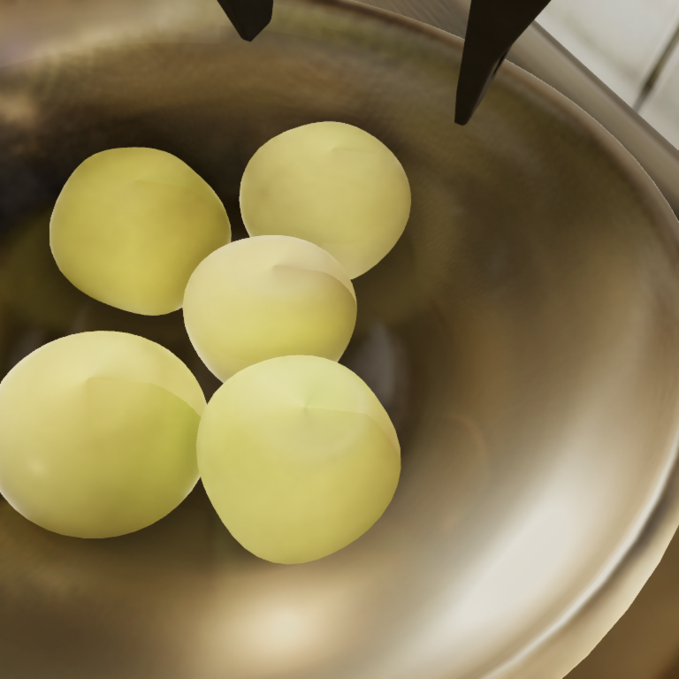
Measured from the camera, the closer of point (565, 166) and the peeled onion at (293, 468) is the peeled onion at (293, 468).
Seen from the camera, the peeled vegetable at (308, 166) lies at a depth of 20.4 cm.
Between the peeled vegetable at (308, 166) and the peeled onion at (293, 468), the distance is 11.3 cm.
In camera coordinates, point (350, 578) has a depth of 15.8 cm.
Measured from the camera, point (505, 347) is 21.1 cm away.
Between point (13, 443) and point (14, 180), the more distant from the lens is point (14, 180).
